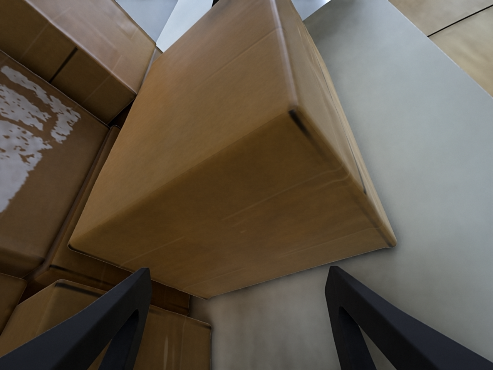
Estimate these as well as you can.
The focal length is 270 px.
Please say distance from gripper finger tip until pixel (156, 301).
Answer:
0.098 metres
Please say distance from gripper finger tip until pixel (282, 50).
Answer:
0.088 metres
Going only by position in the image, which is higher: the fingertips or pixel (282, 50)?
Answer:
pixel (282, 50)
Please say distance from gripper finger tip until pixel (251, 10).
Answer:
0.135 metres
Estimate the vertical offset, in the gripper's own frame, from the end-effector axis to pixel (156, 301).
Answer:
down by 0.065 metres
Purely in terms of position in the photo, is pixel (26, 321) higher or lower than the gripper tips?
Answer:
lower
